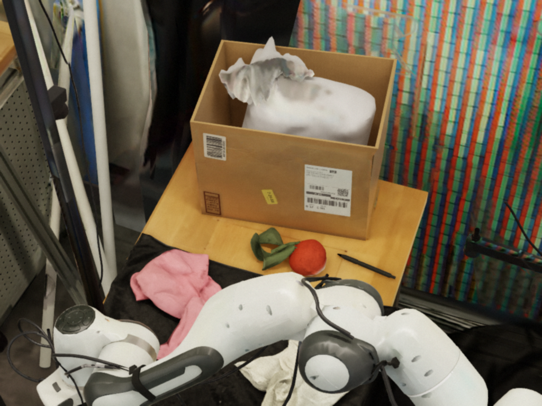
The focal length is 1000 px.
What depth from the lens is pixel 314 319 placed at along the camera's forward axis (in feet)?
5.13

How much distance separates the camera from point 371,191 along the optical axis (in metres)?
2.16

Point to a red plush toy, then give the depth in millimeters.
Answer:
(308,260), 2158 millimeters

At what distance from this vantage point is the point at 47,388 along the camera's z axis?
5.807 feet

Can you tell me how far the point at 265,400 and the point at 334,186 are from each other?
0.47 m

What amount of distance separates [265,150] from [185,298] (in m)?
0.35

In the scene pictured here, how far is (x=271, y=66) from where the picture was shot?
82.44 inches

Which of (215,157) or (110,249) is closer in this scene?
(215,157)

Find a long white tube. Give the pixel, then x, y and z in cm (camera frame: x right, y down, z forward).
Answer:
(102, 144), at (-45.1, -15.8, 268.4)

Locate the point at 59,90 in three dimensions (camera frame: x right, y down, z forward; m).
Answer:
(-0.340, -0.182, 1.614)

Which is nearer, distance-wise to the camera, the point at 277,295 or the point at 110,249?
the point at 277,295

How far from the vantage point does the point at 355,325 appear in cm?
153.0

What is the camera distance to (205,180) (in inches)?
87.14

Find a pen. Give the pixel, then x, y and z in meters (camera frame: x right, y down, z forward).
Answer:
(375, 270), at (0.227, 0.148, 2.196)

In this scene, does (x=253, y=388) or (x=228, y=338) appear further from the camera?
(x=253, y=388)

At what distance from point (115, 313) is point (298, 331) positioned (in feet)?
2.17

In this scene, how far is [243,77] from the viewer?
213.1 centimetres

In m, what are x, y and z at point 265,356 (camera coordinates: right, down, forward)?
(-0.010, 0.314, 2.049)

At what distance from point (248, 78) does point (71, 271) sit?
1053 mm

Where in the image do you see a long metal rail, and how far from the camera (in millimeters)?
(10, 174), 2535 millimeters

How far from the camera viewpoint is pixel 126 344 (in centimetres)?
169.3
